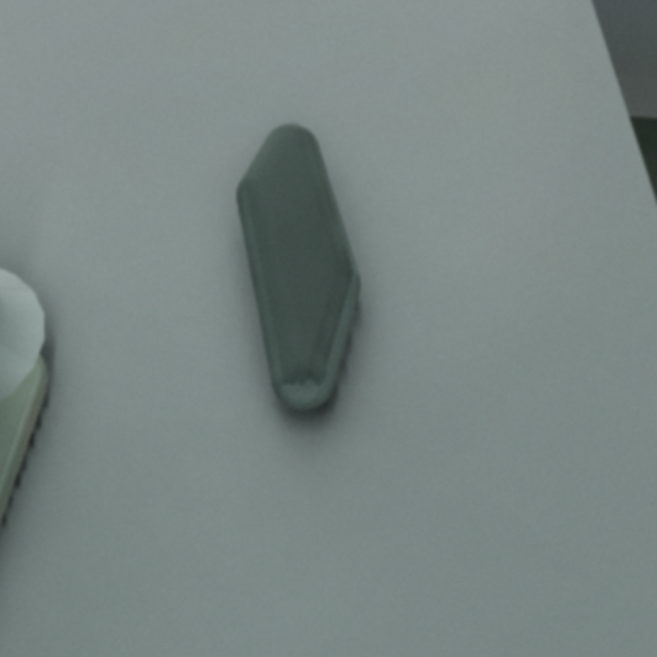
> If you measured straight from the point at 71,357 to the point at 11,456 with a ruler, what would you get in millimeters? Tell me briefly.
Between the point at 71,357 and the point at 11,456, the distance is 49mm.
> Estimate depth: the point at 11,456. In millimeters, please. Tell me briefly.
In camera coordinates, the point at 11,456 has a depth of 320mm.
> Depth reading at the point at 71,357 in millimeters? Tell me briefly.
The point at 71,357 lies at roughly 356mm from the camera.
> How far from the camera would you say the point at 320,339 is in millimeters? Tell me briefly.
From the viewpoint of this photo, the point at 320,339 is 339mm away.
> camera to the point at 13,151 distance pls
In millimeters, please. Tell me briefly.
The camera is separated from the point at 13,151 by 416mm.
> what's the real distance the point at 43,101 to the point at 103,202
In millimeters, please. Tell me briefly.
The direct distance between the point at 43,101 and the point at 103,202 works out to 69mm.
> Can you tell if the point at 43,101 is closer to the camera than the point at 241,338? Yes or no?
No
